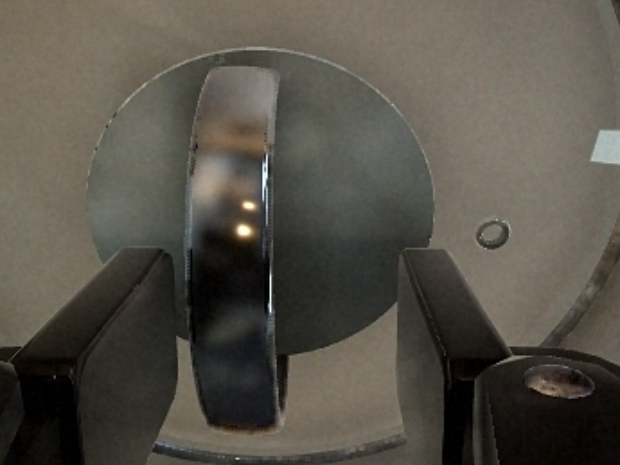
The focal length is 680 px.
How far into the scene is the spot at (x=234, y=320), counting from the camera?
100 mm
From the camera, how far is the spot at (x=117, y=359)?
71 mm
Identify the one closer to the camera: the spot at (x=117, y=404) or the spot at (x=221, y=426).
the spot at (x=117, y=404)
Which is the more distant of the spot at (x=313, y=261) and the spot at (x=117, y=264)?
the spot at (x=313, y=261)
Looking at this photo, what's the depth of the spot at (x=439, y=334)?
65 mm
